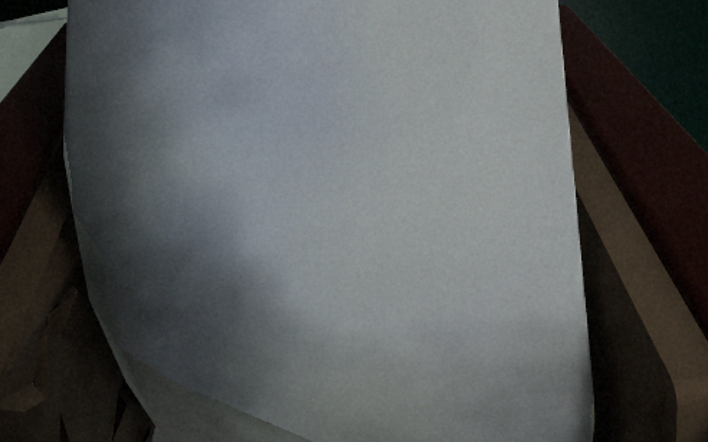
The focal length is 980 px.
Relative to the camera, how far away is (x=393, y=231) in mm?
41

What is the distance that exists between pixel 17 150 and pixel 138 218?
1.1 cm

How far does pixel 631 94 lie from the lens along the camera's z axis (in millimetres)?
54

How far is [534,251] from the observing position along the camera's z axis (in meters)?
0.040

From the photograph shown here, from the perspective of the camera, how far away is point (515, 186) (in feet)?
0.135

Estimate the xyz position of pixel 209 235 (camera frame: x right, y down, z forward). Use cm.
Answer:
(-0.6, 0.1, 4.1)

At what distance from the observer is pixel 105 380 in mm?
50

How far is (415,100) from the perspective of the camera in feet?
0.139

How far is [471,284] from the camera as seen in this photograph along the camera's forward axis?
0.132 feet

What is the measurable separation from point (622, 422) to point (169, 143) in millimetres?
22

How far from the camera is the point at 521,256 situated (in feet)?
0.133

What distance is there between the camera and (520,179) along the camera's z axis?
0.135ft

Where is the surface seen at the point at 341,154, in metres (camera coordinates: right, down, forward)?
(-0.001, -0.003, 0.042)

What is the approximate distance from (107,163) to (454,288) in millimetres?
16

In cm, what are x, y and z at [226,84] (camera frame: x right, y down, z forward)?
(-0.6, -0.6, 4.3)
